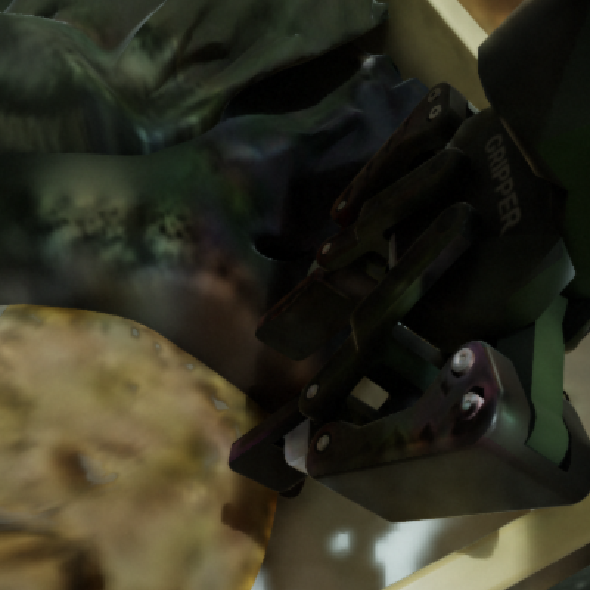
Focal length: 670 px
Which object, the spot at pixel x=311, y=543 or the spot at pixel x=142, y=457, has more distance to the camera?
the spot at pixel x=311, y=543

How far from the camera would you say the spot at pixel x=581, y=111 is, in mm?
approx. 120 millimetres

I'd like the distance from the camera to the spot at pixel x=589, y=376. Give it in mm.
approx. 276 millimetres

What distance separates the spot at pixel x=9, y=573 from the camera, in mm?
approx. 216 millimetres

is the spot at pixel x=313, y=55 further away than 200 millimetres from cam
yes

Please compute the straight-line distance between the spot at pixel x=313, y=55 and the spot at pixel x=581, y=111. Give it in mm.
approx. 181 millimetres

What's the spatial distance between the spot at pixel x=589, y=376 and the spot at pixel x=9, y=573, in mm?
approx. 221 millimetres

How far is the spot at pixel x=285, y=248 from me, looking through this camera, in mm?
approx. 334 millimetres

